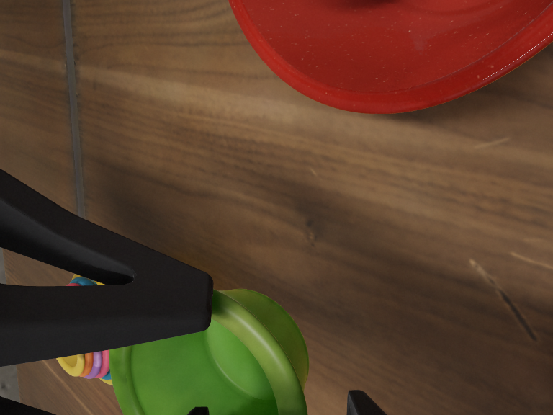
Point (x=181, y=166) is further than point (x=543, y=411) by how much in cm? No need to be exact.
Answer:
Around 15cm
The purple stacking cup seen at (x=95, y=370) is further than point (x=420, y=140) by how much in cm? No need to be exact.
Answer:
Around 14cm
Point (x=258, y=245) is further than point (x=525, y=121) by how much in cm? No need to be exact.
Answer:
Around 12cm
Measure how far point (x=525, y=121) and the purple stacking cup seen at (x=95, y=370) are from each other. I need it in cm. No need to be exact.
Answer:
Around 31cm
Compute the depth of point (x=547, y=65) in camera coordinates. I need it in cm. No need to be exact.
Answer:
Around 19cm
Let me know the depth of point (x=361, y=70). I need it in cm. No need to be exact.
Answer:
Around 19cm
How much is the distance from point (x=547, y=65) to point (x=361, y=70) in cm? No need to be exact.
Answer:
Around 6cm
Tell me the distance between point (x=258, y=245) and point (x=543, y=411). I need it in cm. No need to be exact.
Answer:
Around 17cm
